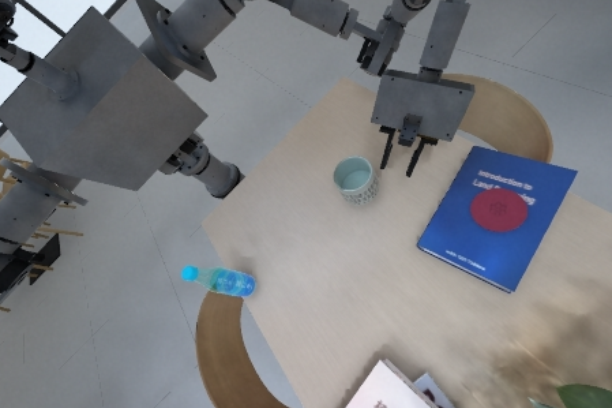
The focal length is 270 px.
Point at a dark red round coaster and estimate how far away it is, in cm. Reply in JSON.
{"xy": [510, 212], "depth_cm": 50.6}
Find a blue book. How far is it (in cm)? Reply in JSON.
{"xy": [460, 235], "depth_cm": 53.2}
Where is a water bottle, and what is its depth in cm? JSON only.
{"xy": [214, 277], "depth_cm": 60.2}
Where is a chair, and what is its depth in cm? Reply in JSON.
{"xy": [226, 369], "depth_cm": 76.8}
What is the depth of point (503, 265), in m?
0.485
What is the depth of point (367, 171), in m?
0.706
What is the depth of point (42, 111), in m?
0.517
